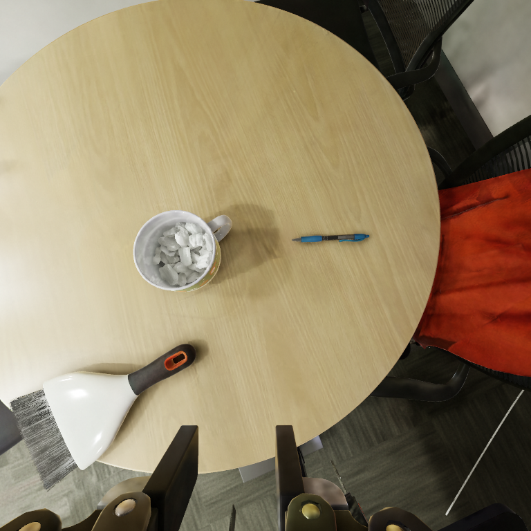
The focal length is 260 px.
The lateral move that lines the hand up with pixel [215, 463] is 6.8 centimeters left.
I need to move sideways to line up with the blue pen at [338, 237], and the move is 14.2 centimeters right.
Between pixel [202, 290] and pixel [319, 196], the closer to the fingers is pixel [202, 290].
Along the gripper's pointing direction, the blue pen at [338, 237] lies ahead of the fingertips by 34.4 centimeters.
